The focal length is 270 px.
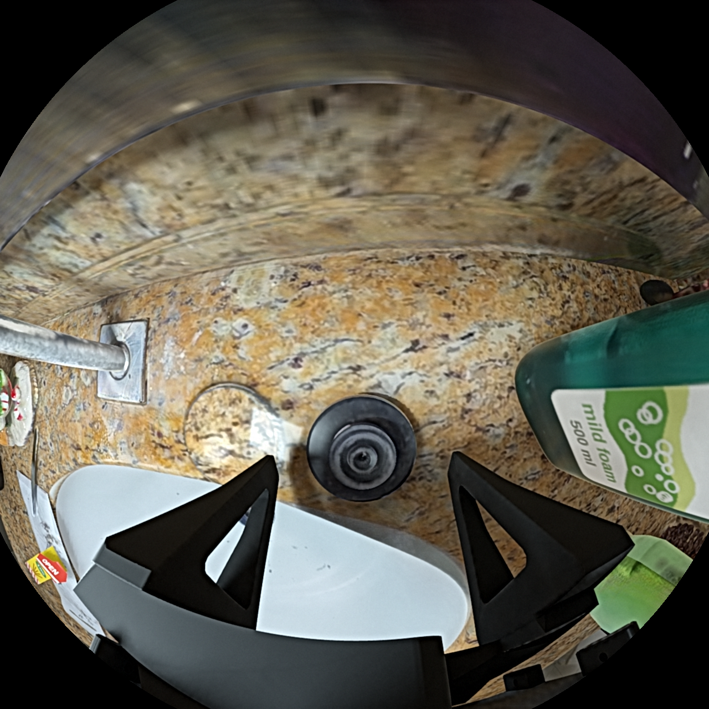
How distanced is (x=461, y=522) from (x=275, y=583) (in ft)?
0.927

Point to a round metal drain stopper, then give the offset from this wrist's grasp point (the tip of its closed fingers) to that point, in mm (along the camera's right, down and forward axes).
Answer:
[354,461], offset (-4, -5, -5)

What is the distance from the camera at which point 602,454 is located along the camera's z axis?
68mm

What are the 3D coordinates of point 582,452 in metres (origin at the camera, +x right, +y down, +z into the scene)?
(0.095, 0.041, 0.080)

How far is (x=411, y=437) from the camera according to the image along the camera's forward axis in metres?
0.112

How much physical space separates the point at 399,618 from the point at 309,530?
0.138 meters

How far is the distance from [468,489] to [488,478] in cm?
1.3

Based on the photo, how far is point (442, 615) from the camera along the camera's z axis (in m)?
0.142

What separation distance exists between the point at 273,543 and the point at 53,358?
0.964 ft

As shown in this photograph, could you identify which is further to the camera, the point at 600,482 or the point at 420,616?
the point at 420,616

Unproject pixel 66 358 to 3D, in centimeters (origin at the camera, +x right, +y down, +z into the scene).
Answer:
(-13.6, 0.2, 7.7)

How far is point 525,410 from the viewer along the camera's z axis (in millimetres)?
115

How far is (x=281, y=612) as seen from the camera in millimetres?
206

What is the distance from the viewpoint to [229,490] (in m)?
0.069

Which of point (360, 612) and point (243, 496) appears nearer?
point (243, 496)

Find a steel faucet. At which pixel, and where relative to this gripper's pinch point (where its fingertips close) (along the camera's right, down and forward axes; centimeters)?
[127,368], offset (-13.6, -3.9, 1.5)

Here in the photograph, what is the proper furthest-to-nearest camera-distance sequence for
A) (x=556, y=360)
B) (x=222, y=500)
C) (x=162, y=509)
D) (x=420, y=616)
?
1. (x=162, y=509)
2. (x=420, y=616)
3. (x=556, y=360)
4. (x=222, y=500)

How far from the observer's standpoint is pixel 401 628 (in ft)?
0.510

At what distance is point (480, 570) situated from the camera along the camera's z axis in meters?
0.067
